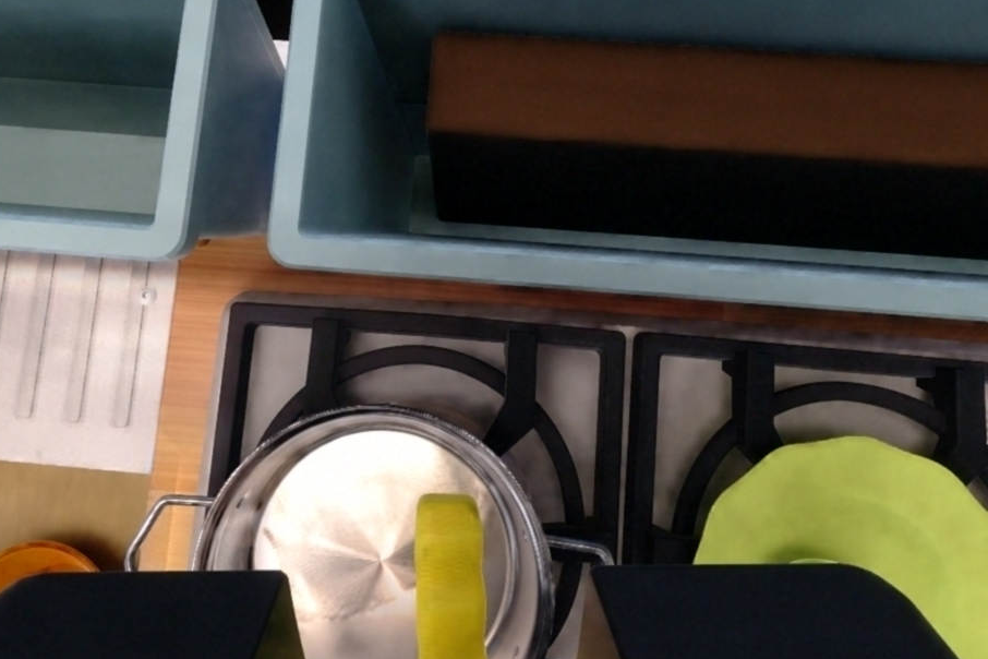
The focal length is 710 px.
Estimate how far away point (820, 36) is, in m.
0.125
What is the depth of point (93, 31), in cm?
14.6
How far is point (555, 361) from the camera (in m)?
0.247
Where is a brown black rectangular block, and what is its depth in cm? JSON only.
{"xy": [783, 152], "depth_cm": 12.7}
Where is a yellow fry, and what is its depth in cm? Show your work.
Location: (455, 537)
Endpoints: (416, 587), (484, 585)
Apparent span = √((484 - 416)² + (587 - 585)²) = 68 px
True span ≈ 1.3 cm
Depth = focal length · true span / apparent span = 710 · 1.3 / 68 = 13.6 cm
